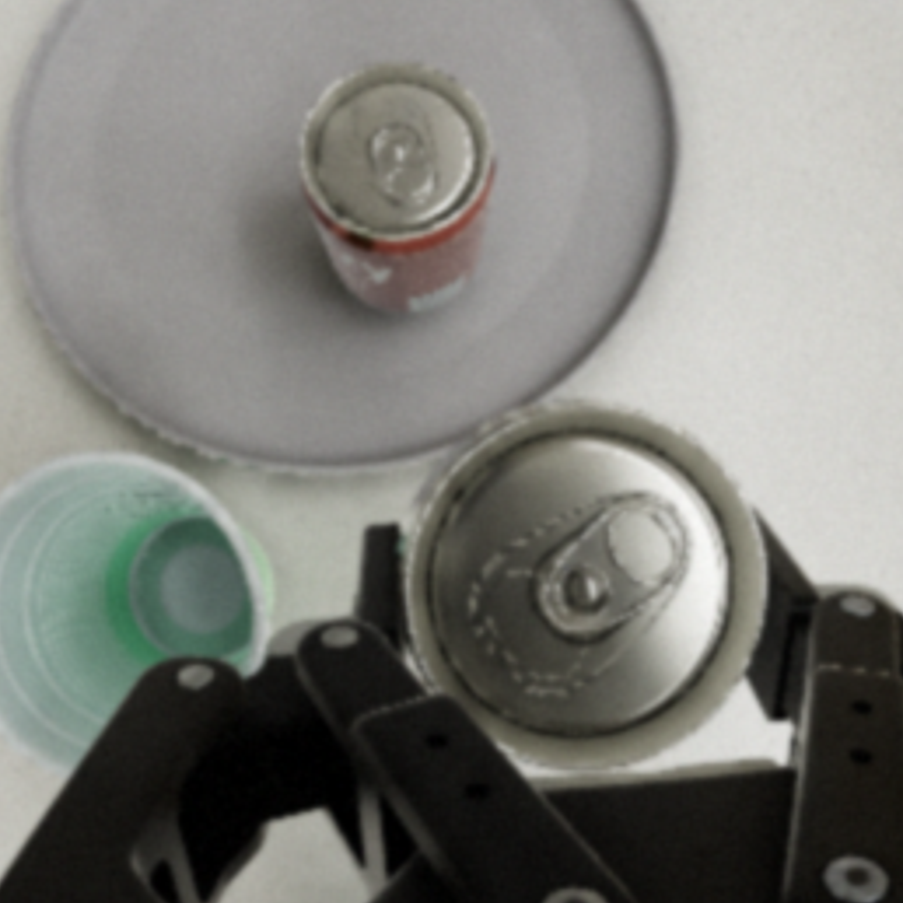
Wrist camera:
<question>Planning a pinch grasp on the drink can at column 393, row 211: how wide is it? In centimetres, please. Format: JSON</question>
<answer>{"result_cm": 5.3}</answer>
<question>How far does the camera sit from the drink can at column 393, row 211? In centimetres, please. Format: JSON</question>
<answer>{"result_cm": 26.0}</answer>
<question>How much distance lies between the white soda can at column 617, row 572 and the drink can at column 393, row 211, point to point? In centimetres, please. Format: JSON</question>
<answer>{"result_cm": 15.5}</answer>
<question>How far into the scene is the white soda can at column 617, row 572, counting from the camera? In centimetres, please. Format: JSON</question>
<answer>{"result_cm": 14.3}</answer>
